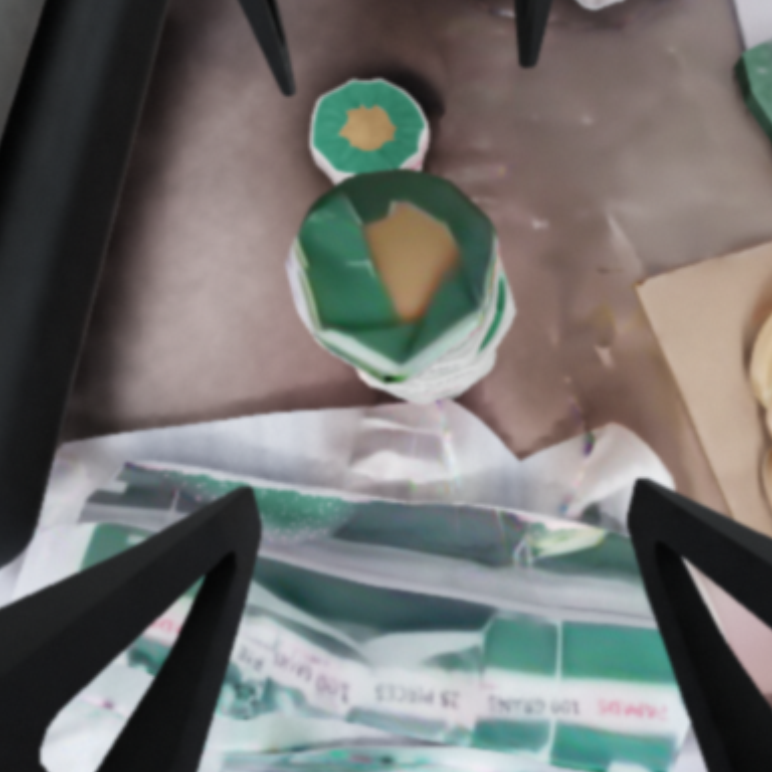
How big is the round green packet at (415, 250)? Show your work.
Physical size: about 9.6 cm
Endpoints: (311, 332), (476, 203)
Size in pixels = sqrt((476 - 311)^2 + (332 - 203)^2) = 209 px
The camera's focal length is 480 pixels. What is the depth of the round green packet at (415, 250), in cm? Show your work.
Depth = focal length * physical size / size in pixels = 480 * 9.6 / 209 = 22.0 cm
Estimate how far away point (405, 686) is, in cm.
24.3
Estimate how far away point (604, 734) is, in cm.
24.8
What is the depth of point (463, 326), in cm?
21.1
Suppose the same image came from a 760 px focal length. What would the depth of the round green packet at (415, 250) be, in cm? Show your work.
Depth = focal length * physical size / size in pixels = 760 * 9.6 / 209 = 34.9 cm
